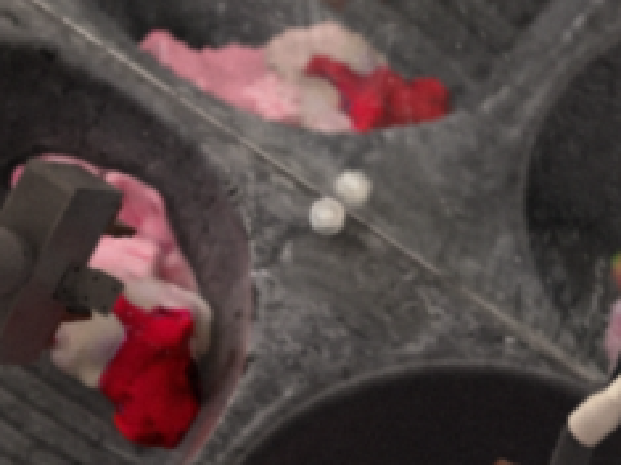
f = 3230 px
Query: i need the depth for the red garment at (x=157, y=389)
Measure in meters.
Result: Approx. 2.49 meters
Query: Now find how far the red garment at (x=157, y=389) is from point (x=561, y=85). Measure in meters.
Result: Approx. 0.48 meters
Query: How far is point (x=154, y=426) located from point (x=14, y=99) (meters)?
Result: Approx. 0.29 meters
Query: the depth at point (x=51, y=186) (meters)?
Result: Approx. 2.26 meters
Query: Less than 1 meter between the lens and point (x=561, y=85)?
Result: No
